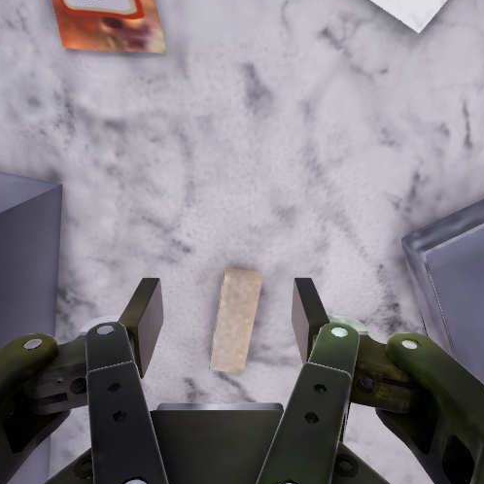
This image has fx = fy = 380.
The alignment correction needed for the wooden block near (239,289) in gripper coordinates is 0.2 in to the right and 1.5 in down.
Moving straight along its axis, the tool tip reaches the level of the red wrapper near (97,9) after 3.5 in.
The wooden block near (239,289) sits 9.9 in from the camera.
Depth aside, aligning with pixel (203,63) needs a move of 0.6 in to the left and 3.8 in up.
